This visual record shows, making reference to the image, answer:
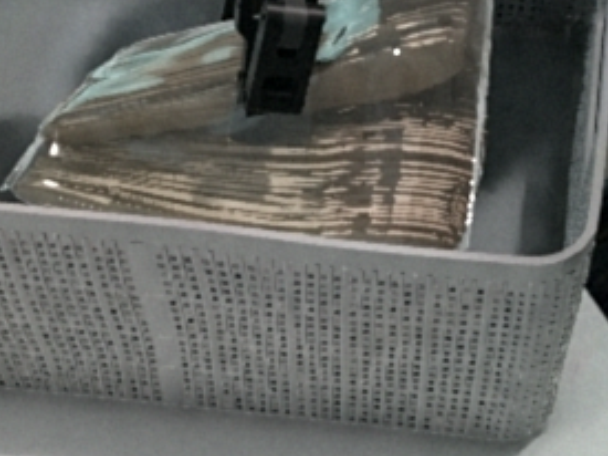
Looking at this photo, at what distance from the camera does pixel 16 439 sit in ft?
2.968

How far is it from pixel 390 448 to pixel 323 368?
0.174 feet

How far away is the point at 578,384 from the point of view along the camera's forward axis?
0.915 metres

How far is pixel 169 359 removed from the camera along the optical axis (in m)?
0.881

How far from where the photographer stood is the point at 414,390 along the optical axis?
87.2cm

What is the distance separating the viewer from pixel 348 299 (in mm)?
823

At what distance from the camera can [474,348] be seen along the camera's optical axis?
0.841 metres

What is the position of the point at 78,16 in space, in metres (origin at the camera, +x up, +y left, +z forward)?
(0.111, 0.118, 1.088)

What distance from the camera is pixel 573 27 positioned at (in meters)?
1.050

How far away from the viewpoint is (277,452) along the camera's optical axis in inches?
35.23

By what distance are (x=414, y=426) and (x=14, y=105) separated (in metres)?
0.284

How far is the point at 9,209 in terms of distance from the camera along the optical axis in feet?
2.680

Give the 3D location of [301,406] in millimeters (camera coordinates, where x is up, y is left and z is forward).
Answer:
(-77, 1, 897)

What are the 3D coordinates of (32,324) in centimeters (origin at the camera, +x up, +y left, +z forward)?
(-4.0, 11.4, 87.6)
